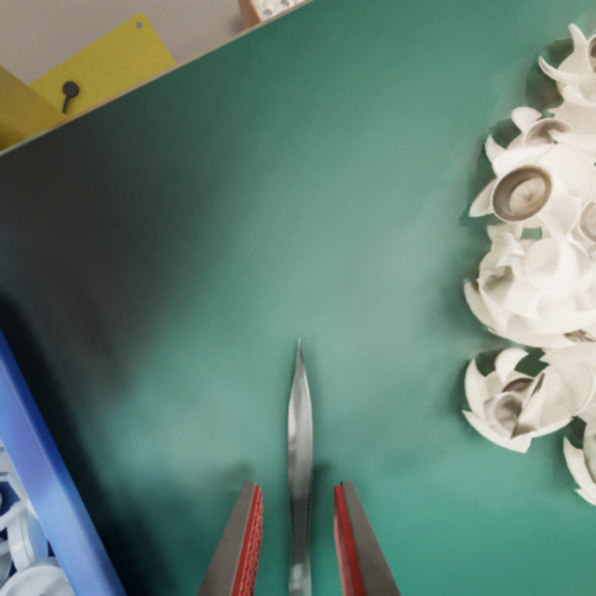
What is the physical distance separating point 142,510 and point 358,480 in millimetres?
110

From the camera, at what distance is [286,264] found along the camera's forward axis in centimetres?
16.9

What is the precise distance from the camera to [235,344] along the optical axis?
170 millimetres

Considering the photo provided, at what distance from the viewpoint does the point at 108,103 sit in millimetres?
168

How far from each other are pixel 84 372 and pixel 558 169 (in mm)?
231

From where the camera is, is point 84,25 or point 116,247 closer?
point 116,247

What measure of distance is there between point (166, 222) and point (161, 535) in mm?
158

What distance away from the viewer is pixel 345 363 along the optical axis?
170 millimetres

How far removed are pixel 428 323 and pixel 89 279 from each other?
0.170 metres

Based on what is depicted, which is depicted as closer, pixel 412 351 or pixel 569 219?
pixel 569 219

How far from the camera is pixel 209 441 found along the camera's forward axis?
0.561ft

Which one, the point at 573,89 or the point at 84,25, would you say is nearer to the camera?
the point at 573,89

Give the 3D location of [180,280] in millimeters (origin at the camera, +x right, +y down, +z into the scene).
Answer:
(-59, -9, 169)

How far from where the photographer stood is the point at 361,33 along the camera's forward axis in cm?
16.7

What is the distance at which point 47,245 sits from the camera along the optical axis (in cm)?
16.9

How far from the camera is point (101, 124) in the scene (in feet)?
0.551

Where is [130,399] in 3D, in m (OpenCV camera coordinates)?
(-0.084, 0.051, 0.171)
